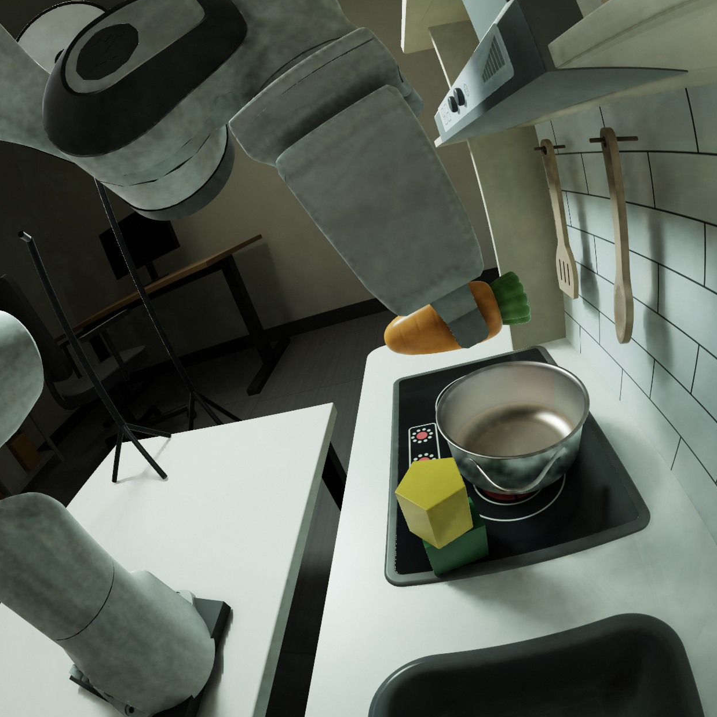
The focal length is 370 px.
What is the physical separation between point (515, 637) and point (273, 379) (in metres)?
1.915

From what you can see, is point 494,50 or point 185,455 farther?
point 185,455

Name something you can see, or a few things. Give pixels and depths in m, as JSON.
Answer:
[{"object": "wooden spoon", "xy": [625, 320], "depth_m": 0.205}, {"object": "yellow block", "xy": [428, 504], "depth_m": 0.180}, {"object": "green block", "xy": [465, 553], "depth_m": 0.207}, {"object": "pot", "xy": [501, 427], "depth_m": 0.318}, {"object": "wooden slotted spatula", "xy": [568, 273], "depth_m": 0.309}]

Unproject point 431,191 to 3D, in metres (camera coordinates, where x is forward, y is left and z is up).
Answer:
(0.099, -0.021, 0.049)

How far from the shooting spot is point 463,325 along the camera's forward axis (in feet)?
0.600

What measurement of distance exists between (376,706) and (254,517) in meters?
0.372

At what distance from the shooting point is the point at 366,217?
0.106 m

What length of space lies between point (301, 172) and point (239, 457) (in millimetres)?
600

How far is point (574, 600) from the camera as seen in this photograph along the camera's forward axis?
162mm

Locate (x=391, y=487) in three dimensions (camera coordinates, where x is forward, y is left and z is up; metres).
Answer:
(0.301, -0.028, -0.109)

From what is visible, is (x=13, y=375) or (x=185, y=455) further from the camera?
(x=185, y=455)

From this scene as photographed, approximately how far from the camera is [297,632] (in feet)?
2.256

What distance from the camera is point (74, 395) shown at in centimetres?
134.1

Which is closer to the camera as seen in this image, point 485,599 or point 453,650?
point 453,650

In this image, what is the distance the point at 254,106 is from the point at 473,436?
0.988ft

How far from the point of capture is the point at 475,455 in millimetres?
231

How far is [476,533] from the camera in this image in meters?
0.200

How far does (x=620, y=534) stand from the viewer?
7.18 inches
